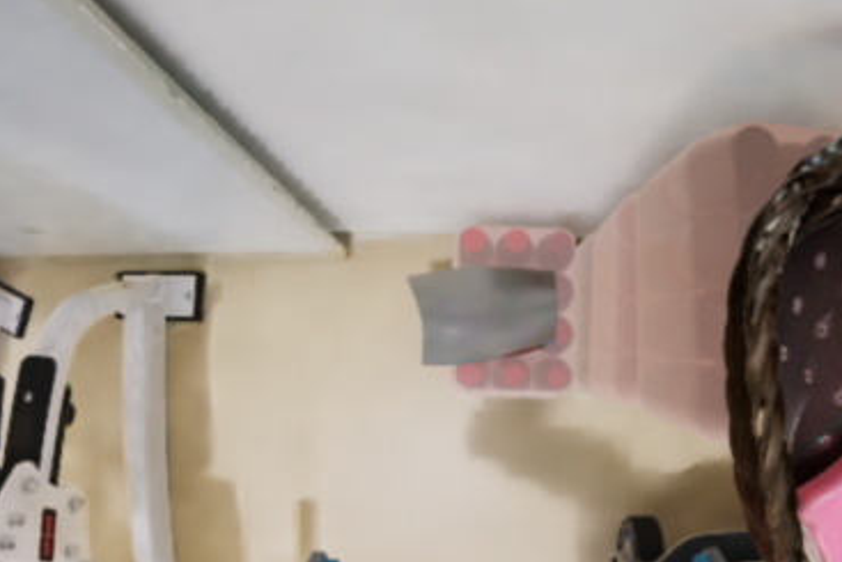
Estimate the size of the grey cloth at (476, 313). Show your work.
Actual span ≈ 18.8 cm
Endpoints: (422, 320), (557, 305)
Span in pixels = sqrt((557 - 422)^2 + (320 - 305)^2) = 136 px
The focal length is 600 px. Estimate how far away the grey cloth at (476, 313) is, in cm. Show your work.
Distance = focal length * actual span / span in pixels = 600 * 18.8 / 136 = 82.9 cm
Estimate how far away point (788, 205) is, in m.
0.261
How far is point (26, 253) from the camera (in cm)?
98.7
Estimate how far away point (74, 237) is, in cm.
86.5
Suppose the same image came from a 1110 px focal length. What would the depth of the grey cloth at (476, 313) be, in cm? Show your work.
Distance = focal length * actual span / span in pixels = 1110 * 18.8 / 136 = 153.4 cm
